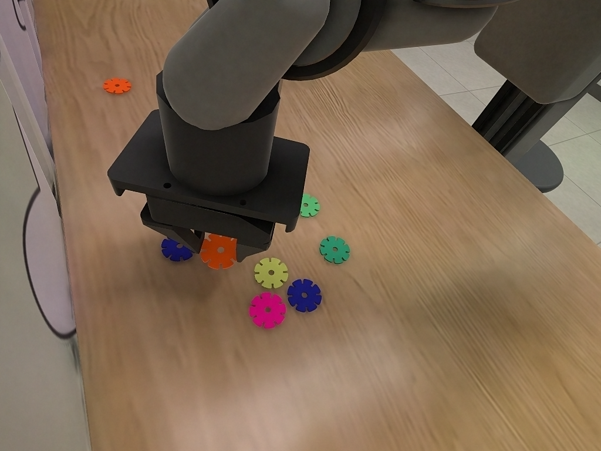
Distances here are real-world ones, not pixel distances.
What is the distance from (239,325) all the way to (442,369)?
0.187 meters

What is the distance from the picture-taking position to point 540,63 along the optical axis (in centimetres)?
45.6

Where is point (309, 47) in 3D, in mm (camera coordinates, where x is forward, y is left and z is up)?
(105, -3, 58)

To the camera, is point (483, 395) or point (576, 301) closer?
point (483, 395)

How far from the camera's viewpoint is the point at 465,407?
10.76 inches

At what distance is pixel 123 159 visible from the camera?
0.561 ft

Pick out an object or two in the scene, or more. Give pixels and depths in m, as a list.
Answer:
- light green snowflake block (307, 201): 0.367 m
- yellow-green snowflake block (267, 267): 0.309 m
- orange snowflake block (109, 88): 0.410 m
- pink snowflake block (264, 303): 0.289 m
- dark blue snowflake block (303, 303): 0.296 m

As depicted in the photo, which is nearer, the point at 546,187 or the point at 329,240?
the point at 329,240

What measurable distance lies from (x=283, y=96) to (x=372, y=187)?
0.662 ft

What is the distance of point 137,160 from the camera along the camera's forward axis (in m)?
0.173

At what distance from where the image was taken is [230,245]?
26.7 cm

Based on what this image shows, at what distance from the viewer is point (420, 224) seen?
38.5cm

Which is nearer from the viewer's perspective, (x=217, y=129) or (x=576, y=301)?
(x=217, y=129)

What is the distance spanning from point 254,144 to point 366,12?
0.240ft

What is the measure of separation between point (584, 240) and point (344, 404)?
0.401 metres

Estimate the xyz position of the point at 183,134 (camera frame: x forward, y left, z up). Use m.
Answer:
(0.141, 0.052, 0.041)

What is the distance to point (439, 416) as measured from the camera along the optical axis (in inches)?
10.44

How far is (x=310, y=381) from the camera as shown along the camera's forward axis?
261 mm
